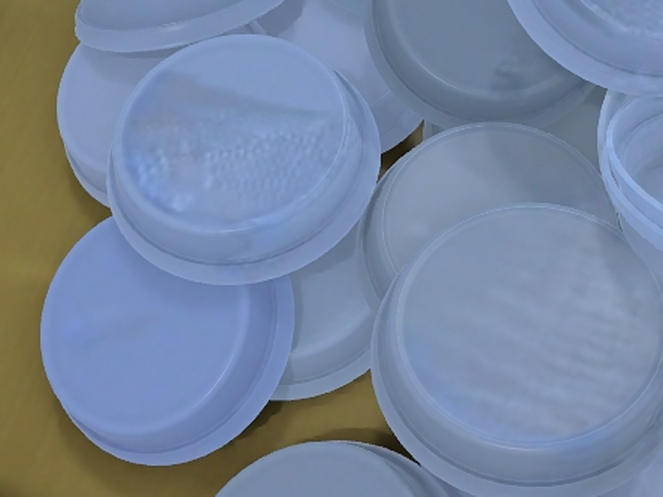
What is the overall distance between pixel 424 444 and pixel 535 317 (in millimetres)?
42

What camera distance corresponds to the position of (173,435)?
10.36 inches

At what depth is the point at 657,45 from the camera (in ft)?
0.751

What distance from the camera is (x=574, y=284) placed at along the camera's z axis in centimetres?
22.9

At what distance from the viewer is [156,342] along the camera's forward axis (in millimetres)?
268

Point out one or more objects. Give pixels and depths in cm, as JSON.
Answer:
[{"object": "white lid", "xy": [563, 312], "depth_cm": 22.5}]

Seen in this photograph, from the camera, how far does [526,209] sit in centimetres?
24.2

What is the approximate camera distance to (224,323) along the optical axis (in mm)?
262

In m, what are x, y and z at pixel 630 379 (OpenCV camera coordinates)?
(0.071, 0.031, 0.213)

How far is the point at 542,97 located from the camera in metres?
0.284

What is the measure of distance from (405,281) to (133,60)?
0.137 metres

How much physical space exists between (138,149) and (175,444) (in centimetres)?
8.6

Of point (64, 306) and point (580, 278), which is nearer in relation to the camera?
point (580, 278)

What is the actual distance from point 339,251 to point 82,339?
0.082 metres

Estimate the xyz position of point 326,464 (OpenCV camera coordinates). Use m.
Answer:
(-0.001, 0.060, 0.252)

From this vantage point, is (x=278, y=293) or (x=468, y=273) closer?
(x=468, y=273)

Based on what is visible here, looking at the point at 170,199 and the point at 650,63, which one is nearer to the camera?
the point at 650,63

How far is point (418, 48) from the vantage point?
0.285 meters
